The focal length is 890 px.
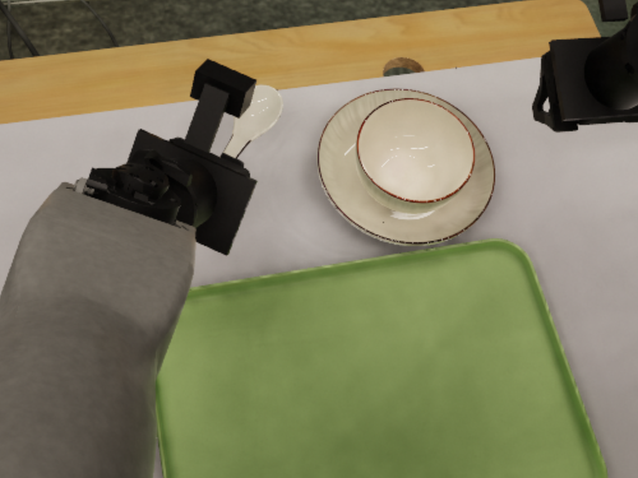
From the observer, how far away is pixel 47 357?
36.5 cm

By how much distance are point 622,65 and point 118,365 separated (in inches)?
17.68

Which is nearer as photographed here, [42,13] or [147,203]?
[147,203]

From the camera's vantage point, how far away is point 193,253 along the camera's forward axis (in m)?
0.510

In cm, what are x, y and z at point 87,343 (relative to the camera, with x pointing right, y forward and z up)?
(-10.0, 38.5, -4.5)

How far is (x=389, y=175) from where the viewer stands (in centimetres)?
89.0

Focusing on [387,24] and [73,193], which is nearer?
[73,193]

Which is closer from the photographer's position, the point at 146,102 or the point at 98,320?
the point at 98,320

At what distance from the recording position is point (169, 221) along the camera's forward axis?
57.1 cm

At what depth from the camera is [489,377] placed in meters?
0.823

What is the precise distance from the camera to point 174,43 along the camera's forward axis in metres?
0.992

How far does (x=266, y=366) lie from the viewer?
0.808m

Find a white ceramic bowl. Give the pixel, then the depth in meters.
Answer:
(424, 170), 0.897 meters

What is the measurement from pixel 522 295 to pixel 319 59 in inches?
13.83

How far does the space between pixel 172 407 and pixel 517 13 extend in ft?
2.029

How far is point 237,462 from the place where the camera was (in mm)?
767

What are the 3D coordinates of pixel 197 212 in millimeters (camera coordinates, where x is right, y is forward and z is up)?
(-88, 640, 19)

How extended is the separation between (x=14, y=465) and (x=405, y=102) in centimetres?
63.1
